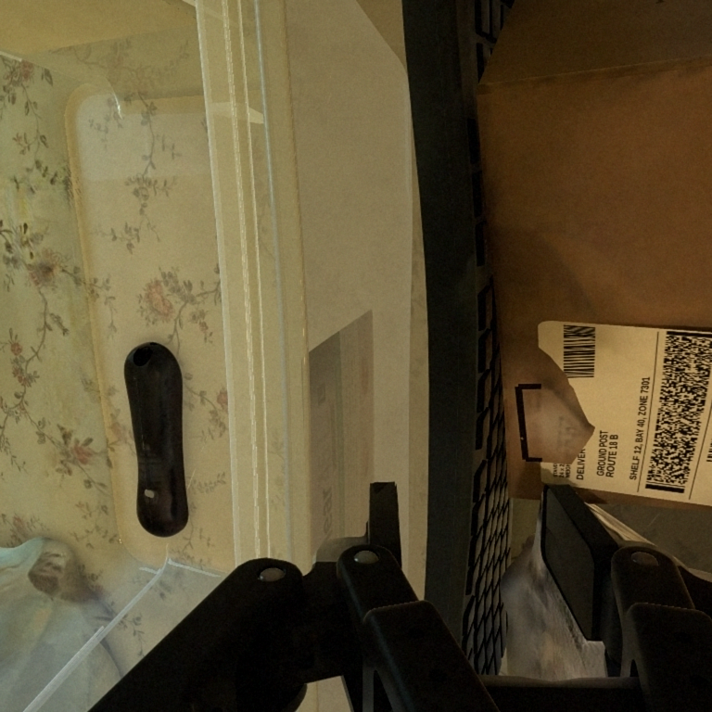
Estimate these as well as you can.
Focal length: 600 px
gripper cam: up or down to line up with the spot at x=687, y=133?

up

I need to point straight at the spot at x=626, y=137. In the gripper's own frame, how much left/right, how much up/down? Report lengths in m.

right: 0.062; up: 0.108

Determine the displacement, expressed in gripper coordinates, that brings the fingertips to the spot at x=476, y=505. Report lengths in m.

right: 0.023; down: 0.048; forward: 0.106

